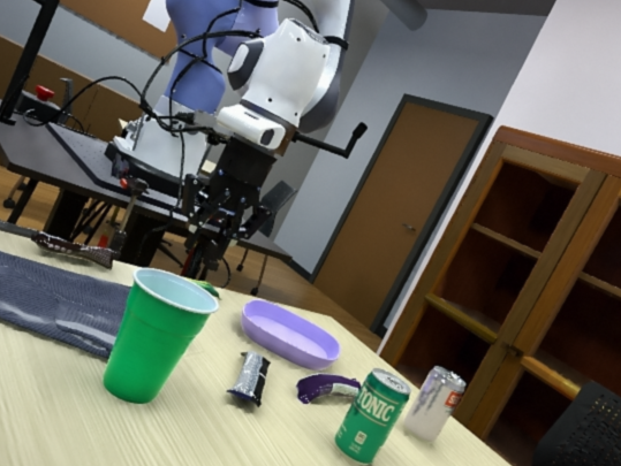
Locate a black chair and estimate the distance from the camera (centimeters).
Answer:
(572,422), 130.5 centimeters

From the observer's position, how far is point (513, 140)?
1880 millimetres

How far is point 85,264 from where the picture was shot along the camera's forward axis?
0.856 metres

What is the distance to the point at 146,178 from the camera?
1114mm

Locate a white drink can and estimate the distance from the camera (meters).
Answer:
(436, 409), 0.801 meters

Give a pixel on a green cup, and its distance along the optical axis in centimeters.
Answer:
(154, 346), 53.2 centimeters

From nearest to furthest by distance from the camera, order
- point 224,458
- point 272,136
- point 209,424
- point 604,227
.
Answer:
point 224,458, point 209,424, point 272,136, point 604,227

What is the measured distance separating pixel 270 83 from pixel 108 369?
417mm

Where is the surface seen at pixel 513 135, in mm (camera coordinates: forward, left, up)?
(1887, -706, 341)

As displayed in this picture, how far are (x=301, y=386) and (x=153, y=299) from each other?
1.021 feet

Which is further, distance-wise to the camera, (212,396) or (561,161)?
(561,161)

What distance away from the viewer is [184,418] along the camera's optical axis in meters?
0.568

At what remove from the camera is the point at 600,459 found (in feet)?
4.165

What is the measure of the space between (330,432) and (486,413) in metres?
1.145

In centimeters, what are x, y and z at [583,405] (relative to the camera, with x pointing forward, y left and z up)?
(131.3, -67.1, -42.5)

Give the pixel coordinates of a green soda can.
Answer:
[381, 415]

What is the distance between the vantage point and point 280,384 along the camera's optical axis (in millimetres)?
767

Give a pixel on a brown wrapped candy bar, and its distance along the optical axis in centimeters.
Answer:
(106, 256), 86.7 centimeters

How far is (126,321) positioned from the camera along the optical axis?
54.0cm

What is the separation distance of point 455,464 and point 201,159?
80.4 centimetres

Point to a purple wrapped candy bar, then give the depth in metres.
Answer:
[313,383], 0.761 metres

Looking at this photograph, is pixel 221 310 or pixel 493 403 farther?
pixel 493 403

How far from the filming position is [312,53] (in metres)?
0.741
